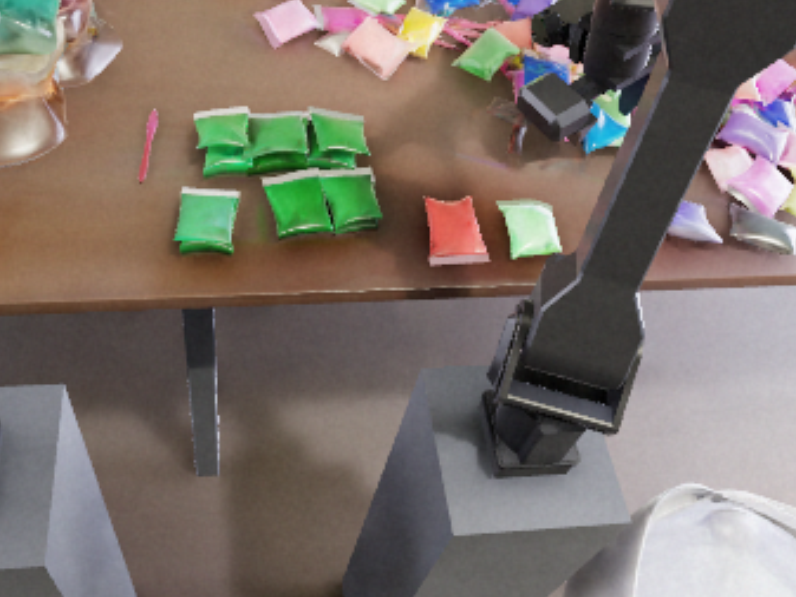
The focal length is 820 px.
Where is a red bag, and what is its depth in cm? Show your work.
Pixel: (457, 225)
Endpoints: (429, 231), (478, 226)
Apparent span = √((478 - 429)² + (231 - 226)²) = 49 px
Physical span ≈ 4.8 cm
Distance = focal length · physical span / apparent span = 820 · 4.8 / 49 = 80.3 cm
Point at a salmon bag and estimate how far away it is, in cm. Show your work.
Pixel: (390, 48)
Endpoints: (357, 28), (400, 63)
Apparent span = √((400 - 357)² + (63 - 28)²) = 55 px
Physical span ≈ 6.6 cm
Distance = focal length · physical span / apparent span = 820 · 6.6 / 55 = 98.4 cm
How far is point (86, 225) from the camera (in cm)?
74.2
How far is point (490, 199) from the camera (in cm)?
80.9
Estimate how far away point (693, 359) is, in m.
1.496
